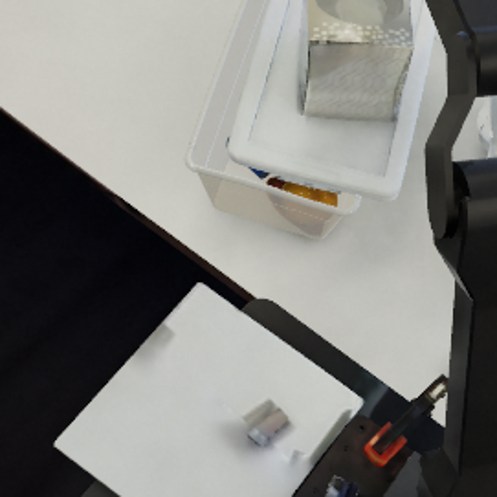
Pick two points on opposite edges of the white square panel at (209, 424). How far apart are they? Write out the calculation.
Real size ≈ 20.6 cm
Edge pixels: (127, 361), (296, 490)
Apparent size = √((296 − 127)² + (490 − 361)²) = 213 px
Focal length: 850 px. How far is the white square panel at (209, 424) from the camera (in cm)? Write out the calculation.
Depth = focal length × real size / apparent size = 850 × 20.6 / 213 = 82.2 cm
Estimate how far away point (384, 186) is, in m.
0.964
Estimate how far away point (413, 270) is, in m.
1.076
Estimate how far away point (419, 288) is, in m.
1.069
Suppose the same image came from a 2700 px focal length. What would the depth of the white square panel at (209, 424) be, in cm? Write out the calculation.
Depth = focal length × real size / apparent size = 2700 × 20.6 / 213 = 261.1 cm
